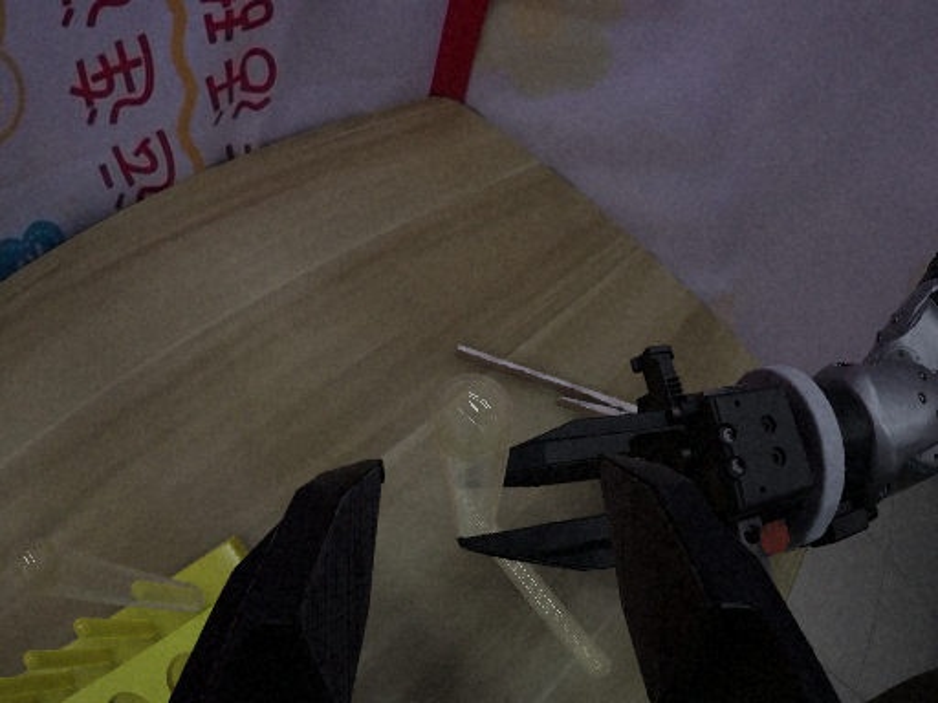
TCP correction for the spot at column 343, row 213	Left: 108mm and up: 33mm
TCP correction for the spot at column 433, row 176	Left: 39mm and up: 61mm
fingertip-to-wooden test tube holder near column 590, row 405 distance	235mm
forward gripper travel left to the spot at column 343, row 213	299mm
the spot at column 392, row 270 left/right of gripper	Left
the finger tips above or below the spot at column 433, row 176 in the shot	Below
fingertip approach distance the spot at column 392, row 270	264mm
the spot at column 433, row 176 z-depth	418mm
